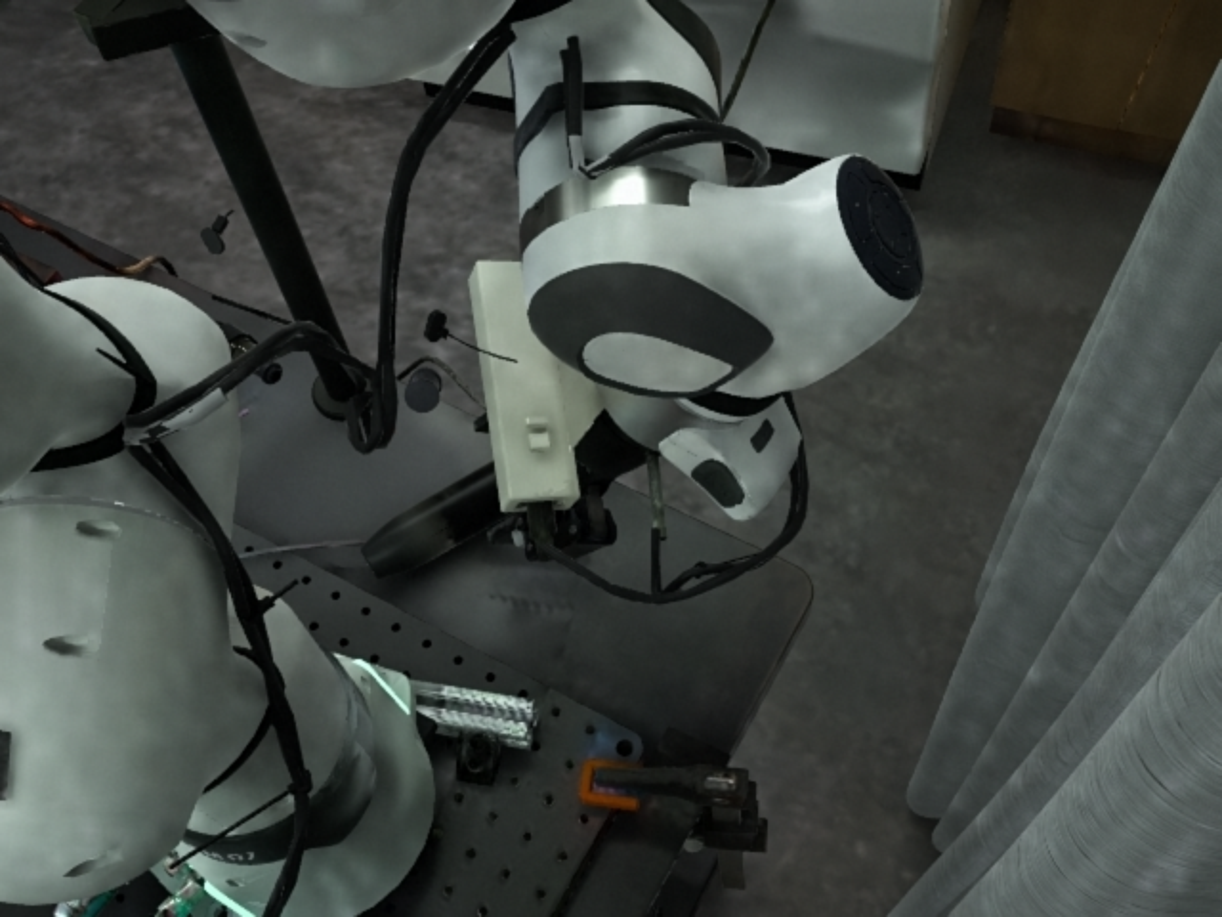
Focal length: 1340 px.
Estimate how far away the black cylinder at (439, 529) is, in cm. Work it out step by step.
True size ≈ 3.7 cm
Endpoints: (423, 500), (450, 548)
Apparent size = √((450 − 423)² + (548 − 500)²) = 55 px
Distance = focal length × true size ÷ apparent size = 1340 × 3.7 ÷ 55 = 90.1 cm
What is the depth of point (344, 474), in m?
0.986
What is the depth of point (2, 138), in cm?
237.0
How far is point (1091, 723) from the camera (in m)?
0.737
